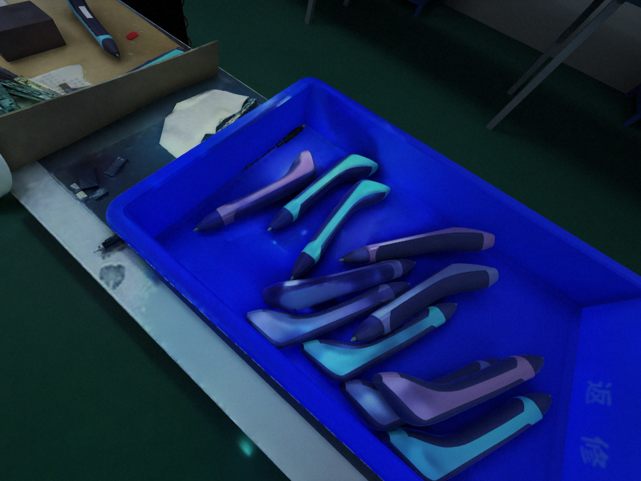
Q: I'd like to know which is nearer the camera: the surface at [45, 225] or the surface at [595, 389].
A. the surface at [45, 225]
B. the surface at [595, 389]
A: A.
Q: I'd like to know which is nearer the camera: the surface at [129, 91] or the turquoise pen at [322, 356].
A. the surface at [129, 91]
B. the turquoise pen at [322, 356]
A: B.
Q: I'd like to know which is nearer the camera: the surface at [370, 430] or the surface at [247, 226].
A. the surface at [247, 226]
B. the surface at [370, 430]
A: B.
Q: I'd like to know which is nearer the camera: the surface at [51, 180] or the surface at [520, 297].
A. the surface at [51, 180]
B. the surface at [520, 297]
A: A.
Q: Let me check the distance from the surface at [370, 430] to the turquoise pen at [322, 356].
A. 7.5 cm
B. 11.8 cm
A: A.
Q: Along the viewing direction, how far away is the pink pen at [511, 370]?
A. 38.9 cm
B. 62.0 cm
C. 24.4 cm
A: C.
